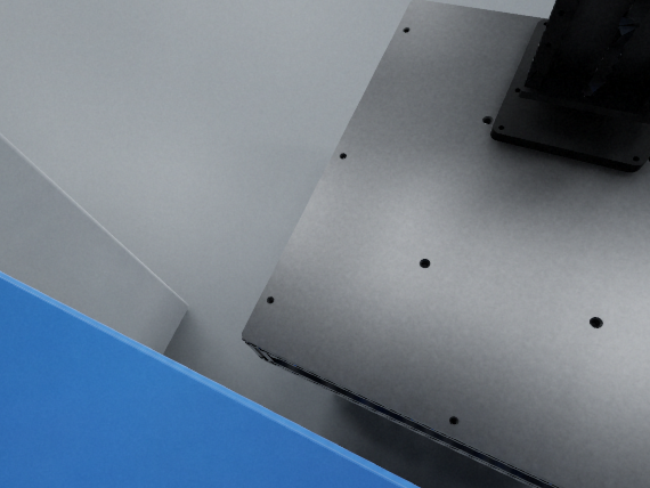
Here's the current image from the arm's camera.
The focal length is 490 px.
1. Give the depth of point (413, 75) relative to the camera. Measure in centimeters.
about 75.8 cm
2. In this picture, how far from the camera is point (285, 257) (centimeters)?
about 65.4 cm
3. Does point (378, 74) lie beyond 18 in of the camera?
yes
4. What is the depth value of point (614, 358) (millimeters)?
about 572 mm
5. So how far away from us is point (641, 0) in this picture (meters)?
about 0.535 m
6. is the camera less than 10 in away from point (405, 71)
no
